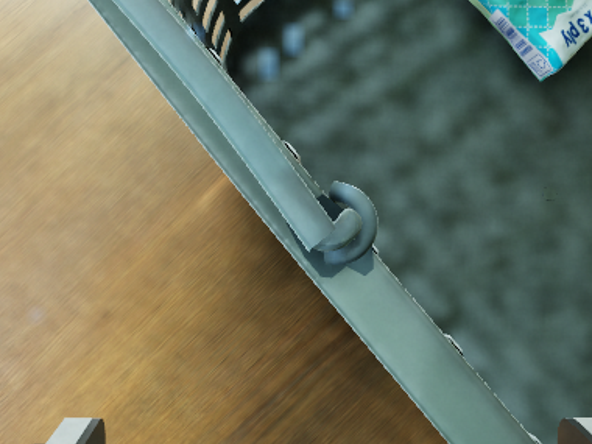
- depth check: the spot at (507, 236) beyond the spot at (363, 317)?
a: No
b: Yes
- b: Yes
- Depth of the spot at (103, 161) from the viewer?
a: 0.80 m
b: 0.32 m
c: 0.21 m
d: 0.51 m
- d: 0.51 m
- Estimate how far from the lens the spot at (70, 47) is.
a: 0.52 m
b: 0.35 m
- a: 0.52 m
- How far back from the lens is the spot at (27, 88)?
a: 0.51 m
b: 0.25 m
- a: 0.51 m
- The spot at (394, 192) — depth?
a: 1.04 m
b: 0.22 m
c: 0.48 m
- c: 0.48 m
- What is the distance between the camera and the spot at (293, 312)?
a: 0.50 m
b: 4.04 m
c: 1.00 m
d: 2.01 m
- a: 0.50 m
